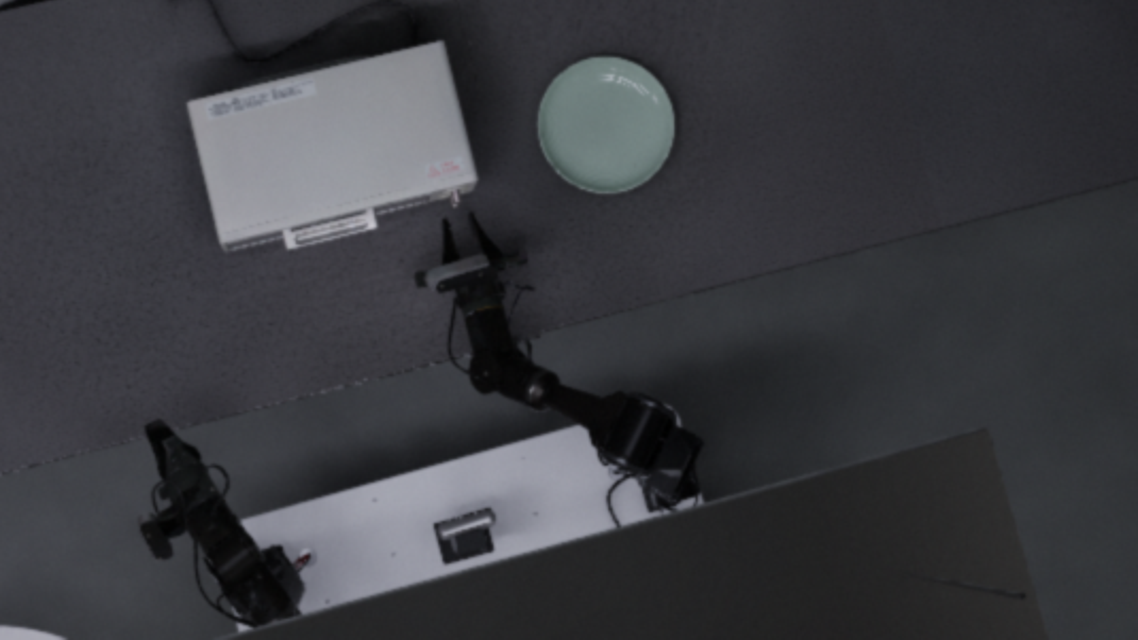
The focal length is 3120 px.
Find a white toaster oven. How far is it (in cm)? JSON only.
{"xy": [275, 128], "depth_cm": 421.8}
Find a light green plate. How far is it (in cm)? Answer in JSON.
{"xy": [592, 98], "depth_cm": 445.8}
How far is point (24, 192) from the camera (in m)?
4.384
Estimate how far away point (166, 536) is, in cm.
403.8
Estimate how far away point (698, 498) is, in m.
4.476
